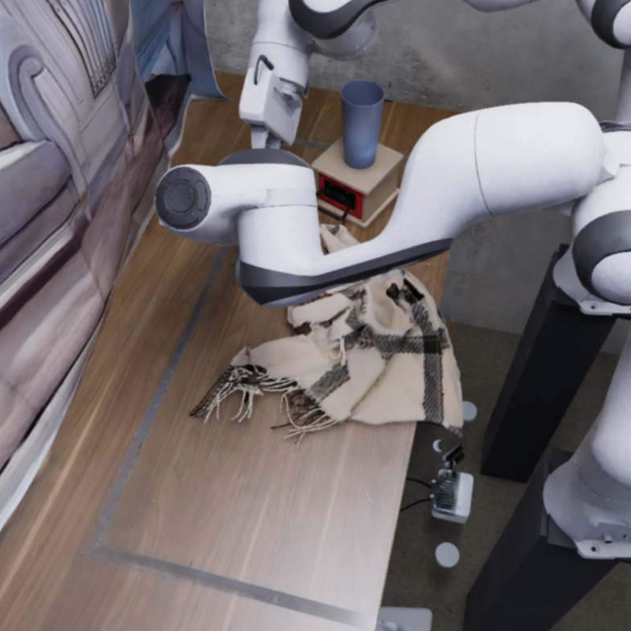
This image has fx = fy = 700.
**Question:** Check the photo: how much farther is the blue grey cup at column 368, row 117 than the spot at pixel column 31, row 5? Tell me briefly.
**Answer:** Around 0.34m, I think.

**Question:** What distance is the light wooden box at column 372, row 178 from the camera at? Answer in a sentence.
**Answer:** It's 1.48m away.

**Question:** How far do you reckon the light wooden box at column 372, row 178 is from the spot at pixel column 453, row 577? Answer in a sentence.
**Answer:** It's about 1.15m.

